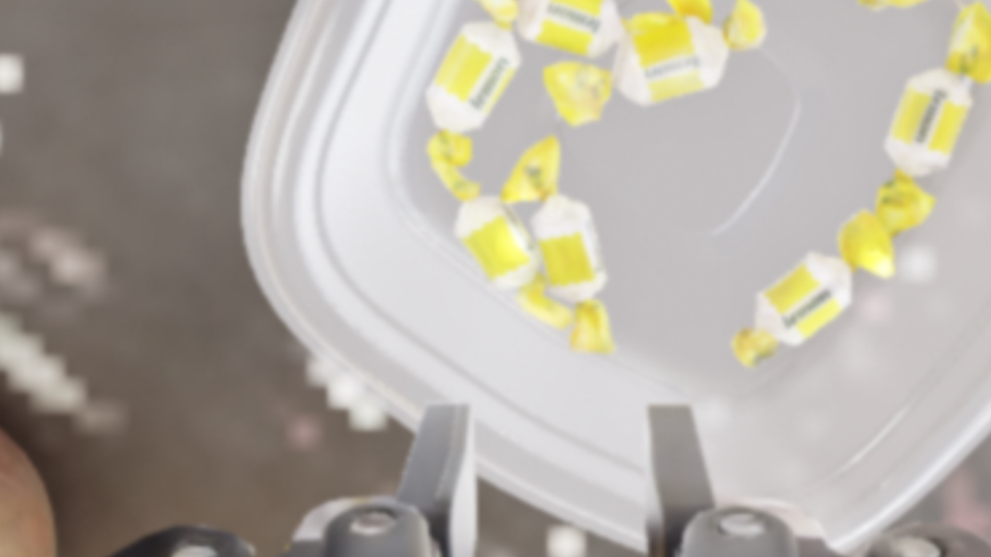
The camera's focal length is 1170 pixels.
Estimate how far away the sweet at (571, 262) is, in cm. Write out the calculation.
Real size ≈ 5.4 cm
Endpoints: (522, 155), (613, 353)
Apparent size = √((613 − 522)² + (353 − 155)²) = 218 px
Distance from the camera = focal length × real size ÷ apparent size = 1170 × 5.4 ÷ 218 = 29.0 cm
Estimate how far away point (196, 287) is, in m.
0.304
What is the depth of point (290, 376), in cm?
31.3
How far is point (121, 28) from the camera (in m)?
0.284
